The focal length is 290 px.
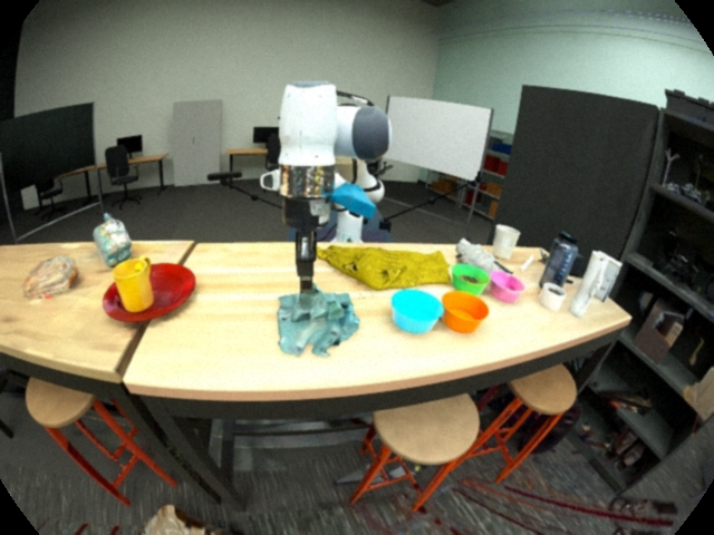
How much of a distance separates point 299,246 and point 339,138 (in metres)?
0.188

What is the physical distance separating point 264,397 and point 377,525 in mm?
994

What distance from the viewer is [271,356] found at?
499 millimetres

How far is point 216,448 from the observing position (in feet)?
3.512

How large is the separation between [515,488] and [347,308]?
4.461ft

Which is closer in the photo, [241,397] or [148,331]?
[241,397]

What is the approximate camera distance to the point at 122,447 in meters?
0.776

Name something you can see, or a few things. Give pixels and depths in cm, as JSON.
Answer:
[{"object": "yellow cloth", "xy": [427, 269], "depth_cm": 80.0}, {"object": "light blue cloth", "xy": [336, 321], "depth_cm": 59.6}, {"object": "stool", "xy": [435, 441], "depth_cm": 66.0}, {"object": "yellow mug", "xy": [137, 287], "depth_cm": 49.9}, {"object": "red plate", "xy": [164, 287], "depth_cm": 62.2}]

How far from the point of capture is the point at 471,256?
2.895 ft

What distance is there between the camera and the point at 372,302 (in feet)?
2.268

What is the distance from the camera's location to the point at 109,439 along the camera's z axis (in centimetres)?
88.7

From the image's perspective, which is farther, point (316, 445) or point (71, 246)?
point (316, 445)

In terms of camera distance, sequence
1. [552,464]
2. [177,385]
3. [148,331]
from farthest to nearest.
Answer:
[552,464], [148,331], [177,385]

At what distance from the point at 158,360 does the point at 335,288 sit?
0.455 m

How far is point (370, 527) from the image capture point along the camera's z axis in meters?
0.847

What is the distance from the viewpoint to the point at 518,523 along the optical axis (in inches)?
31.72

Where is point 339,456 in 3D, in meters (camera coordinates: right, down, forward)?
(-0.083, 0.904, 1.161)

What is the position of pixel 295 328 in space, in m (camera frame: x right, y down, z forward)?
(-0.126, 0.123, 0.563)
